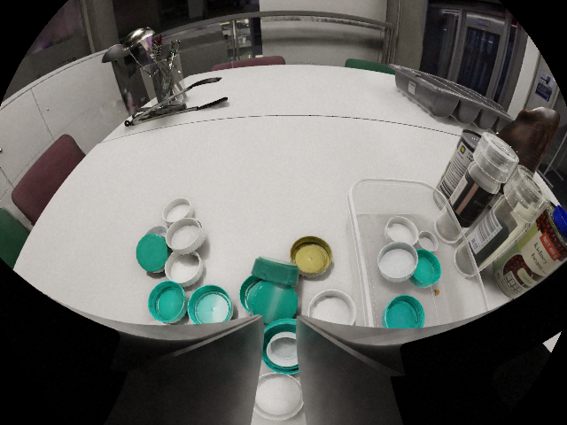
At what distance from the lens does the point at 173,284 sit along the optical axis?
0.175m

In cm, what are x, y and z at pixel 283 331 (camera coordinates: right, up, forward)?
(0.0, -8.8, 13.6)

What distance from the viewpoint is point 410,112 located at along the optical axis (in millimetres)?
471

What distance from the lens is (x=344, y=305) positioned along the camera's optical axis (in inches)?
6.54

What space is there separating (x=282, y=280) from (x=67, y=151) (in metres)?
1.219

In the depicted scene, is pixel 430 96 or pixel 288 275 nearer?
pixel 288 275

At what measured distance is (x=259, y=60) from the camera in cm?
101.5

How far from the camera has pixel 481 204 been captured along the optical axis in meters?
0.143

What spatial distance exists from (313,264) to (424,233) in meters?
0.136

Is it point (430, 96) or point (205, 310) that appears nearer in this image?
point (205, 310)

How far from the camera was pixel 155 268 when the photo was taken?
181 millimetres

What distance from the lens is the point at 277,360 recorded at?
0.414ft

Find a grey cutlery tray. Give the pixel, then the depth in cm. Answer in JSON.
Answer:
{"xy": [447, 92], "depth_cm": 37.9}

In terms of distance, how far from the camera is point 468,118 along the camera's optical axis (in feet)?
1.473

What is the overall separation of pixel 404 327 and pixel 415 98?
0.689 meters

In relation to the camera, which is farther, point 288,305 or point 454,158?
point 454,158

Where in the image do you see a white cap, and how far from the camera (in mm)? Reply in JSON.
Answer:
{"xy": [403, 255], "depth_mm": 181}

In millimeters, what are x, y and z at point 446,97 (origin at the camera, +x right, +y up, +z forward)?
(477, 336, 414)

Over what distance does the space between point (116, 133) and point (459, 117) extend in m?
1.092
